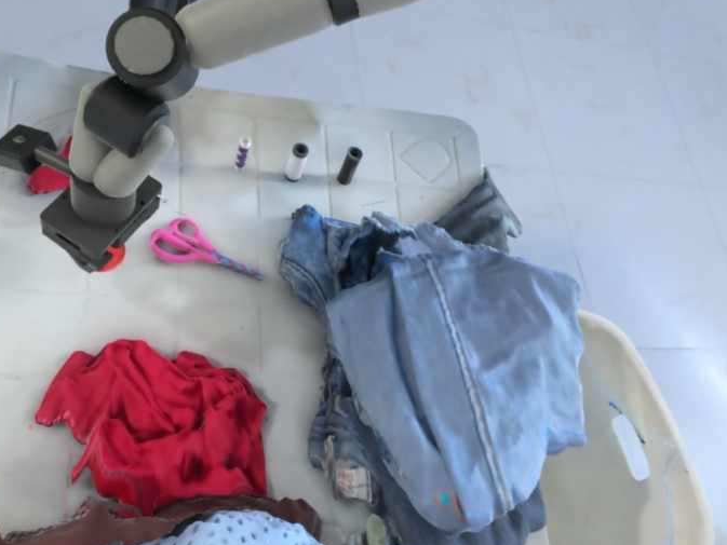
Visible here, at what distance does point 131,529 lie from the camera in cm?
66.1

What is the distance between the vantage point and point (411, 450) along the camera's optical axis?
2.374 feet

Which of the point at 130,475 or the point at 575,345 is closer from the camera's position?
the point at 130,475

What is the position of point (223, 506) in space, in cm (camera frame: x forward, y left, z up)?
(70.5, 12.9, -21.7)

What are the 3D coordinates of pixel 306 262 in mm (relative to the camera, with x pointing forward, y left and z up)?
(885, 65, 11)

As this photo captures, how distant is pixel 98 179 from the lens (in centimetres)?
68.0

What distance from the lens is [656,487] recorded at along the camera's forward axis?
874 millimetres

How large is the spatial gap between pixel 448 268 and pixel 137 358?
13.36 inches

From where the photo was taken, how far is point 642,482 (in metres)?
0.891

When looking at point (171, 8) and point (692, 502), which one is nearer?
point (692, 502)

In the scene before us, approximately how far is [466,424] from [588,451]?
0.302 metres

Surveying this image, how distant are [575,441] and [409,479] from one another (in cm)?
19.3

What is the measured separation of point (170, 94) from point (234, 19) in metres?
0.086

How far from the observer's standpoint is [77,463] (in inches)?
28.62

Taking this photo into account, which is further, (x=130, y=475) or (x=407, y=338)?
(x=407, y=338)

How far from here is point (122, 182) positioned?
0.680 meters

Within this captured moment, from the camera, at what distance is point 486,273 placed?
83.9 cm

